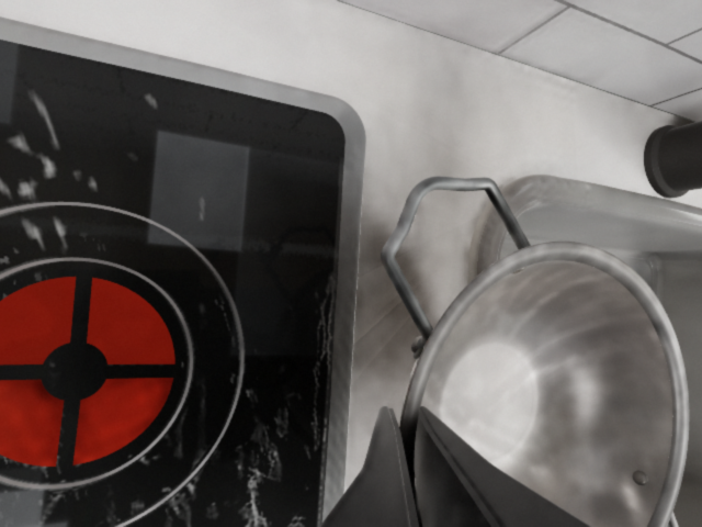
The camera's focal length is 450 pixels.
Is the separation between pixel (633, 385) and the camera under 10 inches? Write 1 for yes and 0 for no. Answer: 1
Which of pixel (267, 52) or pixel (636, 290) is the shorter distance from the camera? Answer: Pixel (636, 290) is closer to the camera.
Pixel (0, 512) closer than 3 inches to the lens? Write 1 for yes and 0 for no. Answer: 0
Estimate how far from the lens pixel (562, 343) is. Answer: 5.7 inches, roughly.
How much distance separates the camera from pixel (591, 469)? Answer: Pixel (591, 469) sits about 5.5 inches away.
Estimate, in the real 3D scene, the distance from pixel (636, 290) to pixel (267, 52). Answer: Approximately 5.3 inches.
How far away does pixel (189, 519) sit from the point where this was shot? Answer: Somewhere near 5.2 inches.
what's the real distance pixel (189, 519) to pixel (591, 469) Answer: Somewhere around 4.9 inches.
